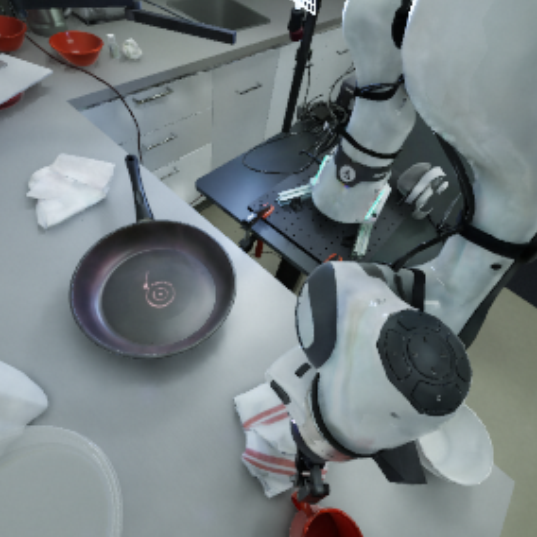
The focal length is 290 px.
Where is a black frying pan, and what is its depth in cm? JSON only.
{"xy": [121, 311], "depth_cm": 58.2}
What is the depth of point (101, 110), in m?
1.03
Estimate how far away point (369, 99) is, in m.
0.47
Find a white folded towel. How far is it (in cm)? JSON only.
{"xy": [72, 190], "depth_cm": 70.2}
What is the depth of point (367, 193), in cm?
61.0
